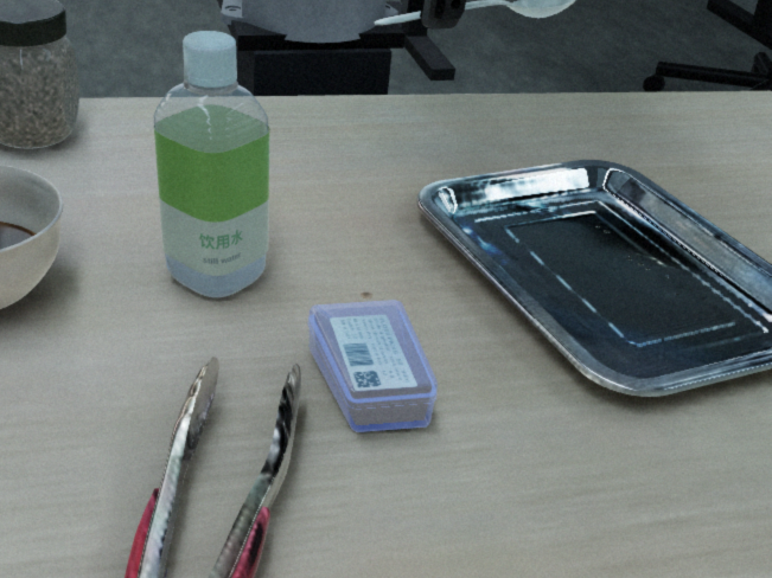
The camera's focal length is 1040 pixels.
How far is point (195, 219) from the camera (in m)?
0.621
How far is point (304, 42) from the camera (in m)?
1.025
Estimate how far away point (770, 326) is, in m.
0.660
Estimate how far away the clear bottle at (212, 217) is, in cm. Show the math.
Real size ~ 13.0 cm
Endpoints: (212, 87), (212, 297)
Apparent size = 297 - 87 = 210 px
Distance from the camera = focal length * real size / apparent size = 1040 * 13.0 / 210 = 64.4 cm
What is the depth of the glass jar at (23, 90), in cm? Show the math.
Real size ~ 7.9 cm
Endpoints: (23, 46), (25, 148)
Apparent size = sqrt((25 - 23)**2 + (148 - 46)**2) = 102 px
Distance from the camera = focal length * real size / apparent size = 1040 * 7.9 / 102 = 80.5 cm
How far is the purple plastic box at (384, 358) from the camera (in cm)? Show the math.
Real size ~ 5.5 cm
Endpoints: (328, 384), (420, 343)
Apparent size = sqrt((420 - 328)**2 + (384 - 343)**2) = 101 px
Distance from the camera = focal length * real size / apparent size = 1040 * 5.5 / 101 = 56.6 cm
